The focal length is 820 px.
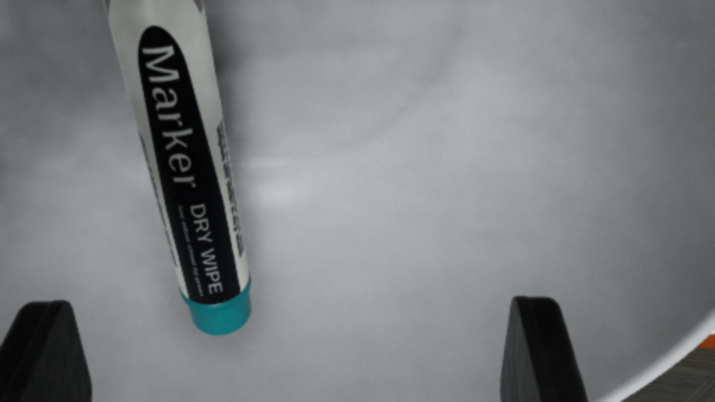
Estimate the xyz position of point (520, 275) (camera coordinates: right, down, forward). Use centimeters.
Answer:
(3.5, 1.6, 17.5)

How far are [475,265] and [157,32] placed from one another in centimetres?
8.9

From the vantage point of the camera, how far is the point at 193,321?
0.615ft

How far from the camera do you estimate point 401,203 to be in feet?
0.636

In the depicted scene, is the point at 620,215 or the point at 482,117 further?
the point at 482,117

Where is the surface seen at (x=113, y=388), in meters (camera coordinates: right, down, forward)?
(-0.055, 0.042, 0.183)

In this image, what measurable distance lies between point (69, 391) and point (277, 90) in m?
0.086

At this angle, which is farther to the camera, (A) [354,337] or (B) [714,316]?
(A) [354,337]

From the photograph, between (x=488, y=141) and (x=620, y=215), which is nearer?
(x=620, y=215)

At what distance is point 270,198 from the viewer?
0.654 ft

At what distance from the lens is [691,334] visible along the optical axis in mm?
138

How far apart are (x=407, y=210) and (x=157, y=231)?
2.37 inches

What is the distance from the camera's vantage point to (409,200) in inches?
7.60

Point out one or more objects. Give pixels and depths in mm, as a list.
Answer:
- teal marker (200, 246): 165 mm

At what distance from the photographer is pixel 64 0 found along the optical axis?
164mm

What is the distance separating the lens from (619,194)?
15.5cm

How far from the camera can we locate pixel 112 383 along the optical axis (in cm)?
18.4

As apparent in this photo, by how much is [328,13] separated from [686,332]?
9.1cm
